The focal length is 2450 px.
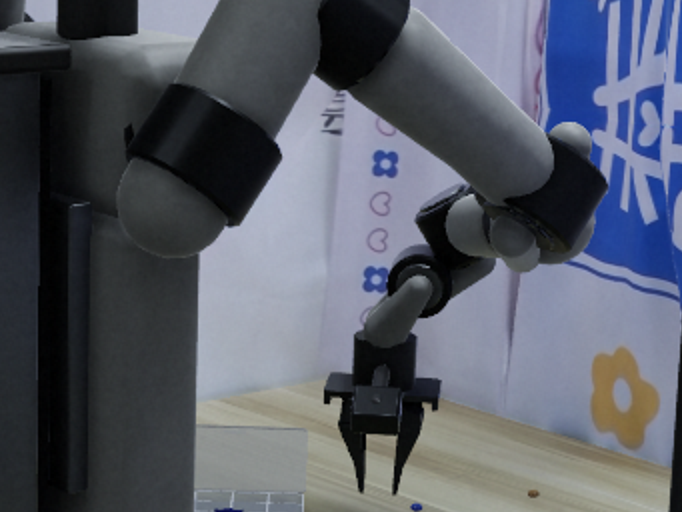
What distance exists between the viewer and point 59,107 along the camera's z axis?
5.996 feet

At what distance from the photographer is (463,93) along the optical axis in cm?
178.9

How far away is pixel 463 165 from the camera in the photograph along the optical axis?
5.980ft

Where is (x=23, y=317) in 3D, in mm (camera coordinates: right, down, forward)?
(-230, 44, 1788)

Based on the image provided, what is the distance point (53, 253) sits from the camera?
1.813 m

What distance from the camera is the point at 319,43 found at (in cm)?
174.4

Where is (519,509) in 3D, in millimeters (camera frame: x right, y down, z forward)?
(169, 240, 2318)

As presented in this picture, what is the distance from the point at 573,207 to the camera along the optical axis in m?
1.852

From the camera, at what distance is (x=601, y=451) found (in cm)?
252.6

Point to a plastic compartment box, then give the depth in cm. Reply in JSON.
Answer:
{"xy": [231, 469], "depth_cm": 228.4}

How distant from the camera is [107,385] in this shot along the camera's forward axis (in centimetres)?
181.8
